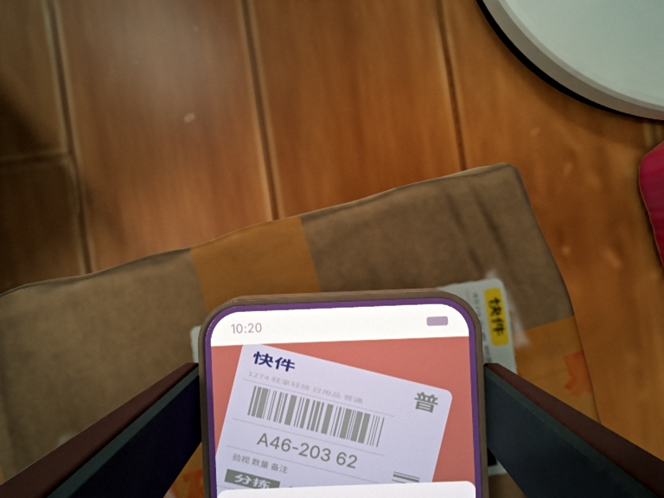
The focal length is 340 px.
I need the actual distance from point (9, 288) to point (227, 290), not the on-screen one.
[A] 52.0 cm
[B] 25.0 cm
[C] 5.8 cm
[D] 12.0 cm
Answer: [B] 25.0 cm
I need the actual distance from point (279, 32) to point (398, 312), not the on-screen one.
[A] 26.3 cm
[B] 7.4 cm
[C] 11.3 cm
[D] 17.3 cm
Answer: [A] 26.3 cm
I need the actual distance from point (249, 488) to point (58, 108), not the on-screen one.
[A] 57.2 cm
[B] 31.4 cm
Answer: [B] 31.4 cm
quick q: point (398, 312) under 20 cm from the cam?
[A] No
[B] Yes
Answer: [B] Yes
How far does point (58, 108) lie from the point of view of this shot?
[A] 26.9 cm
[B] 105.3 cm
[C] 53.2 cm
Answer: [A] 26.9 cm
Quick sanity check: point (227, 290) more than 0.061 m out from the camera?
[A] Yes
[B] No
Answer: [A] Yes
